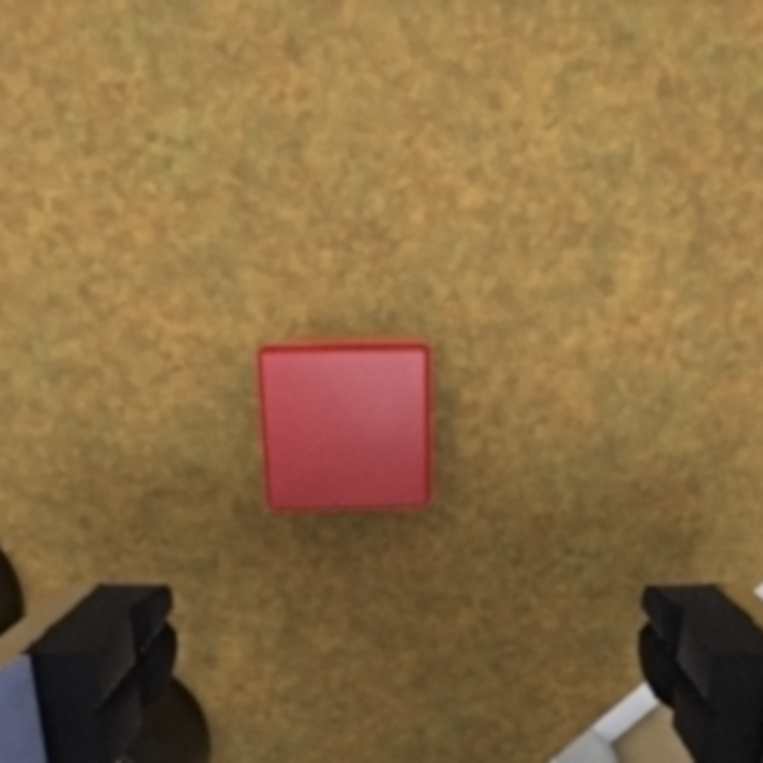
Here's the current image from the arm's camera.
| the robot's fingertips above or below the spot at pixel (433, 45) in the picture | below |
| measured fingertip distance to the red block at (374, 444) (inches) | 1.3 |
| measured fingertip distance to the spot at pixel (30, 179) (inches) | 5.6 |
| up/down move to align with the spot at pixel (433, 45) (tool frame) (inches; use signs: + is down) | -4.6 |
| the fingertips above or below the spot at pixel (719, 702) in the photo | above |
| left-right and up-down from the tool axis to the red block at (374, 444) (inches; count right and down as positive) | (-0.3, -0.9) |
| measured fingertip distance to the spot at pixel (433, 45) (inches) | 5.2 |
